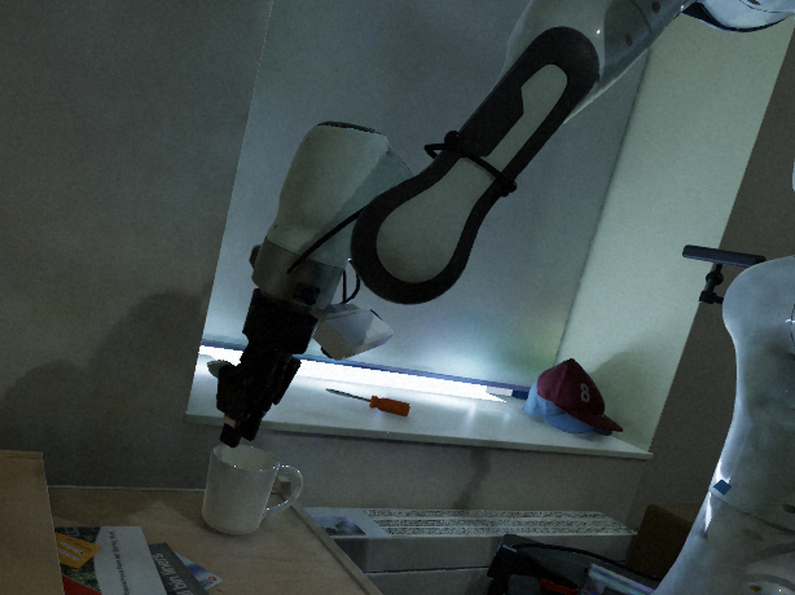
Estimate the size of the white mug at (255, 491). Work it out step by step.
Physical size: about 12.4 cm
Endpoints: (206, 484), (296, 498)
Apparent size = sqrt((296 - 206)^2 + (498 - 484)^2) = 91 px
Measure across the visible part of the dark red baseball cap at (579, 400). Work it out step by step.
Physical size: about 23.7 cm
Endpoints: (547, 368), (609, 430)
Apparent size = sqrt((609 - 547)^2 + (430 - 368)^2) = 88 px
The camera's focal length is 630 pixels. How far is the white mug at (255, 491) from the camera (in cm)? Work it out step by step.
Distance from the camera = focal length * physical size / apparent size = 630 * 12.4 / 91 = 85.8 cm
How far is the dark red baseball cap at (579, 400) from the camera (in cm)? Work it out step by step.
Distance from the camera = focal length * physical size / apparent size = 630 * 23.7 / 88 = 169.7 cm
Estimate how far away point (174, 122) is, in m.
0.911
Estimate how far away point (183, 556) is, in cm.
74.9
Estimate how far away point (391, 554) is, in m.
1.163
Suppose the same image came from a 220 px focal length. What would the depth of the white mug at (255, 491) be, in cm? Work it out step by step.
Distance from the camera = focal length * physical size / apparent size = 220 * 12.4 / 91 = 30.0 cm
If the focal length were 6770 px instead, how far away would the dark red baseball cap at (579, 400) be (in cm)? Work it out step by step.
Distance from the camera = focal length * physical size / apparent size = 6770 * 23.7 / 88 = 1823.3 cm
